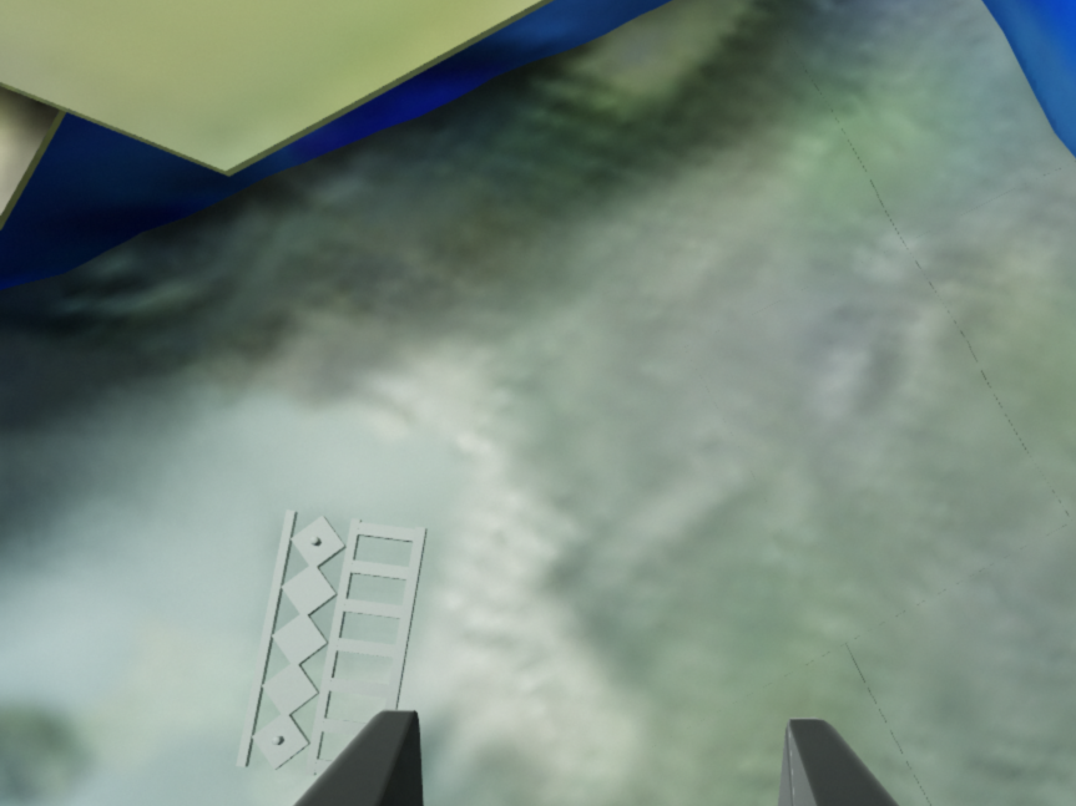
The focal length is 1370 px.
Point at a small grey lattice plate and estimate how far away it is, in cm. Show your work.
Position in the image: (321, 551)
Opposite edges: (309, 774), (357, 519)
Apparent size = sqrt((357 - 309)^2 + (774 - 519)^2) = 259 px
Real size: about 2.8 cm
Distance = focal length * real size / apparent size = 1370 * 2.8 / 259 = 14.8 cm
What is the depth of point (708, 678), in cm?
15.7
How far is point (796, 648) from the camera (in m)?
0.157
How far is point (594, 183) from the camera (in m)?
0.172
